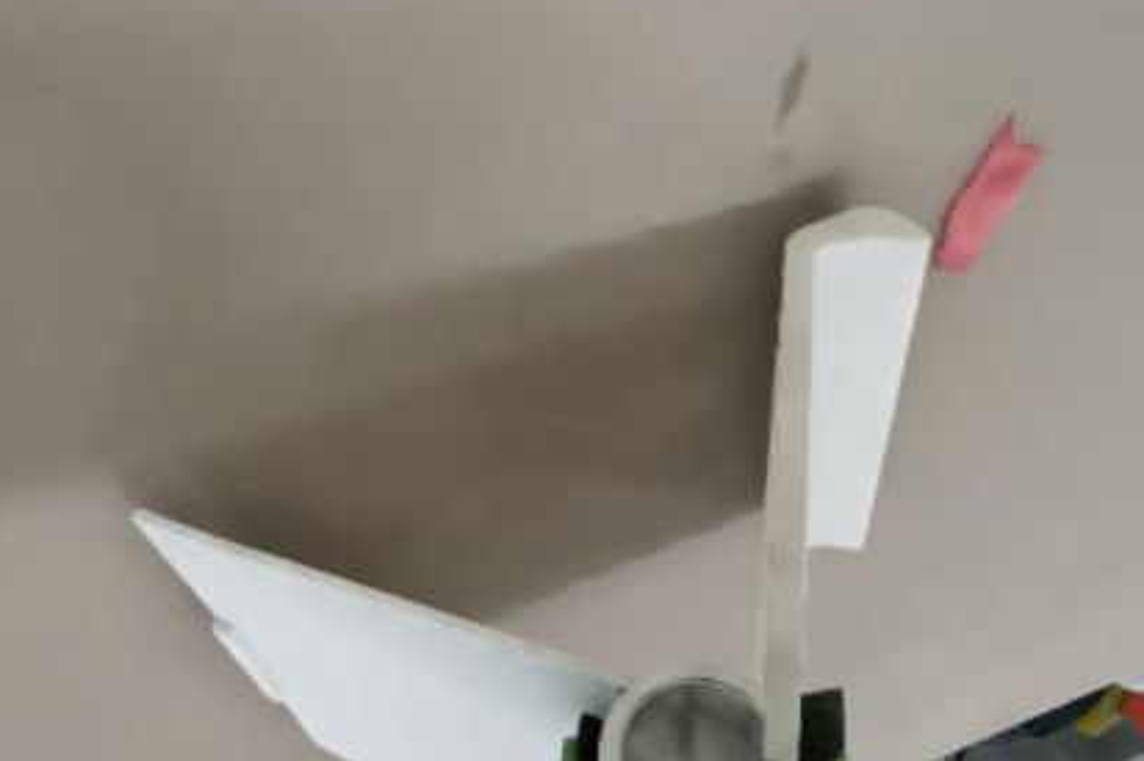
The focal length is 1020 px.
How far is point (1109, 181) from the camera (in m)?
0.24
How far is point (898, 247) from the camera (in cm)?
18.5
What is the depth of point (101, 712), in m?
0.22
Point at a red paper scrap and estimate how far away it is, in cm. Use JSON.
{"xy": [993, 172], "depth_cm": 21.3}
